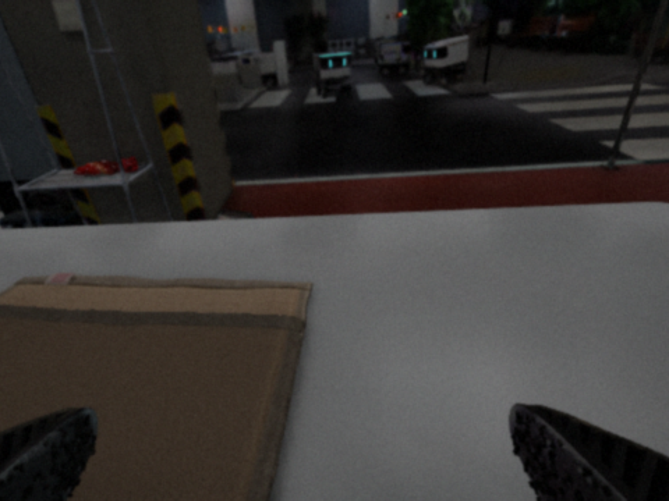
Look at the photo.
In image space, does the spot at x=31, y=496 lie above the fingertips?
no
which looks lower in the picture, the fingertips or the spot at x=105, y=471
the spot at x=105, y=471
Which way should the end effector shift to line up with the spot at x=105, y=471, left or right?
left
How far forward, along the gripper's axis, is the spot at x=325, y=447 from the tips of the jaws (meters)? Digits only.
0.084
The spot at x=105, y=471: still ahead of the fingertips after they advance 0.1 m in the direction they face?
no
